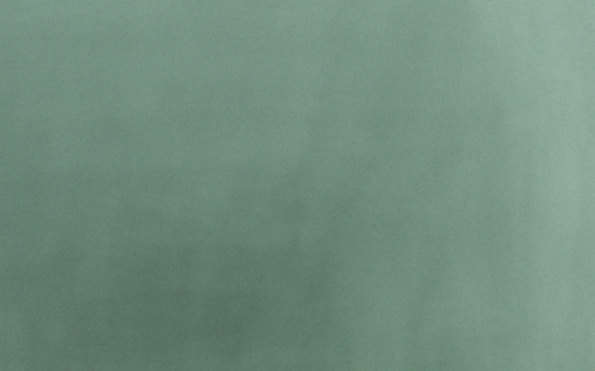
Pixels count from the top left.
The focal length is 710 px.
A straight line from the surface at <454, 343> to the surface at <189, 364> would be 1 inch long.
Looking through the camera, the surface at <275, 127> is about 2 inches away.
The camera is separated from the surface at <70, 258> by 2 inches.
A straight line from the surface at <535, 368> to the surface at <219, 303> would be 1 inch long.
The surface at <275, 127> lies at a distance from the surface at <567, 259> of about 1 inch.
